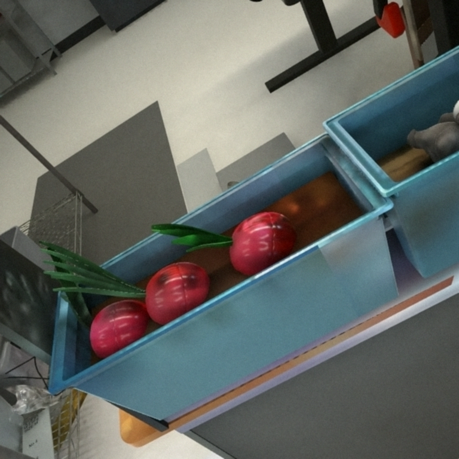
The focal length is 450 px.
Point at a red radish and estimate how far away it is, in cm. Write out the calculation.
Pixel: (164, 301)
Opposite edges: (53, 275), (205, 298)
Apparent span = sqrt((205 - 53)^2 + (298 - 275)^2) = 154 px
True span ≈ 11.3 cm
Distance from the camera = focal length * true span / apparent span = 450 * 11.3 / 154 = 33.0 cm
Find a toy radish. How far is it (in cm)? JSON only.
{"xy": [270, 242], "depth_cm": 31.7}
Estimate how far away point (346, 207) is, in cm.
32.4
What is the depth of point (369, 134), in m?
0.350
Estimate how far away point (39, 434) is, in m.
1.138
